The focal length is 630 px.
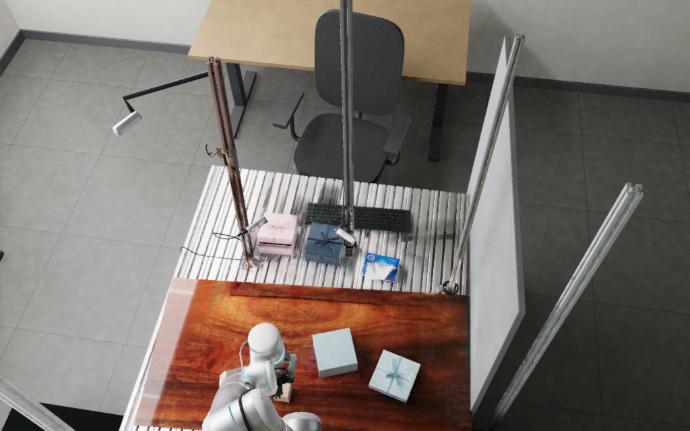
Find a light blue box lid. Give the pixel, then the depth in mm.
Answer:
(397, 383), 2316 mm

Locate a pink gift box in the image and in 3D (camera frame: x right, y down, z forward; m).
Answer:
(287, 228), at (-0.241, 0.055, 2.639)

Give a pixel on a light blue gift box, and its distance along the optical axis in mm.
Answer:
(328, 358), 2332 mm

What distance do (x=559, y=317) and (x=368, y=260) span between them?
3.380ft

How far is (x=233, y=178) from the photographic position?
2.134 metres

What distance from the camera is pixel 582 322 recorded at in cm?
328.7

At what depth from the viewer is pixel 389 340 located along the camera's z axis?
244.8 cm

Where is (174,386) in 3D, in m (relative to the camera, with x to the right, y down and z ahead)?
(-0.639, 0.639, 2.358)

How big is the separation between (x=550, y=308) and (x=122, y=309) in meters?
2.272

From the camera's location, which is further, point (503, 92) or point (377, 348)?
point (377, 348)

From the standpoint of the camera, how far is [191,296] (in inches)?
101.14

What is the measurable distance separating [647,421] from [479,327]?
1.350 meters

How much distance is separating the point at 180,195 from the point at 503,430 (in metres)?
2.230

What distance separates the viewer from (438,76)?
3299mm

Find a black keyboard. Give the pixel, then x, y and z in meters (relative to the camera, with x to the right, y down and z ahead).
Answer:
(364, 217), at (0.087, 0.010, 2.751)

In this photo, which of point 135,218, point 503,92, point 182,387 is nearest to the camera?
point 503,92

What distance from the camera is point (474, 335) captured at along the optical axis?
2.340 meters

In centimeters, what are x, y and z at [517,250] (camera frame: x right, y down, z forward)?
(47.0, 9.4, 171.6)

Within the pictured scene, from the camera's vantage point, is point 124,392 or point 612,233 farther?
point 124,392

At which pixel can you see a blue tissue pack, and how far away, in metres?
[387,264], 2.589 metres

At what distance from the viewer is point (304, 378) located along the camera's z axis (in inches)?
93.23

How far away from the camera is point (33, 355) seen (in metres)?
3.230
